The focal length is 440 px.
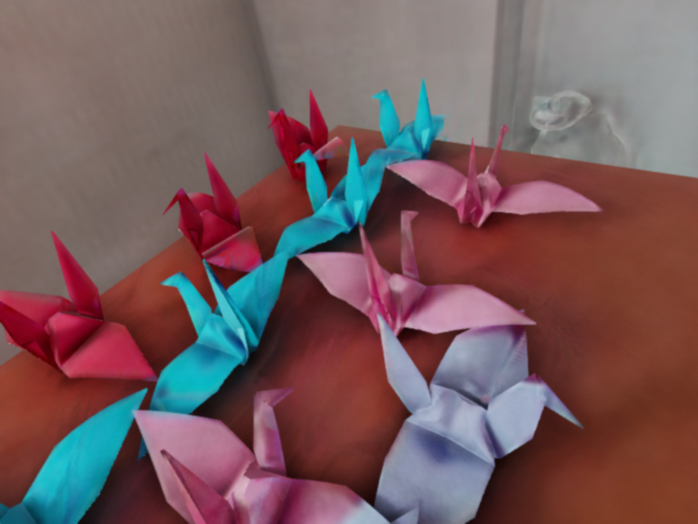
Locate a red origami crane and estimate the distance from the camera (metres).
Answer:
(204, 226), 0.272 metres

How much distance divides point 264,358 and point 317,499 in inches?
3.32

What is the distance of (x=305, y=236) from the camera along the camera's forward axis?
0.880ft

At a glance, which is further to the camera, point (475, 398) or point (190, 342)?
point (190, 342)

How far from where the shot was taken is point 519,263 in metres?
0.24

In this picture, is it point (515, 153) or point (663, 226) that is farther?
point (515, 153)

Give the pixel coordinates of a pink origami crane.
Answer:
[366, 296]

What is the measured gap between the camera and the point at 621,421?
0.560 ft

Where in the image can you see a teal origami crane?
(259,289)

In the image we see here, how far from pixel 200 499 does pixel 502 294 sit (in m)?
0.17

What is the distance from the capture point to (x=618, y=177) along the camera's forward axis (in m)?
0.29

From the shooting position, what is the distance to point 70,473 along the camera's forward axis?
0.557 ft

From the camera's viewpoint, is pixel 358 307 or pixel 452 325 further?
pixel 358 307

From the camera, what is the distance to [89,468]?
0.17 m

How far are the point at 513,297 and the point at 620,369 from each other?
0.187 feet

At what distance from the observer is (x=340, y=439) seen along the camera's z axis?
182 mm

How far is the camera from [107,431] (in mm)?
179

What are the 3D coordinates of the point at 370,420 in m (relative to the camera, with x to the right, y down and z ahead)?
(0.009, 0.067, 0.187)

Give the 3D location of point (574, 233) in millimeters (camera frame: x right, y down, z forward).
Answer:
(132, -17, 256)

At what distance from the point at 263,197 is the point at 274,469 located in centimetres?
22.4
